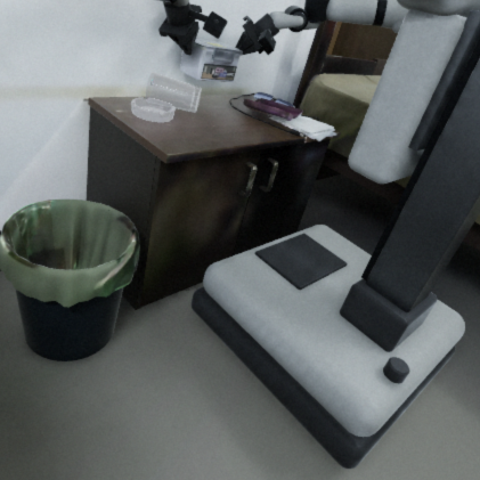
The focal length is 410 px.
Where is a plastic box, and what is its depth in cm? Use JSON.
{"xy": [203, 56], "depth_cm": 99.5}
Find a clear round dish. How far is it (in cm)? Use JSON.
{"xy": [154, 113], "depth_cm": 88.5}
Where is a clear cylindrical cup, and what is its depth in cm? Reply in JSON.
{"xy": [176, 88], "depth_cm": 96.2}
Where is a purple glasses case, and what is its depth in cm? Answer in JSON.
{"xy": [265, 107], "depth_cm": 107.7}
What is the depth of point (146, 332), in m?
0.965
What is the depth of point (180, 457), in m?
0.740
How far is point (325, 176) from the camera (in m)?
2.011
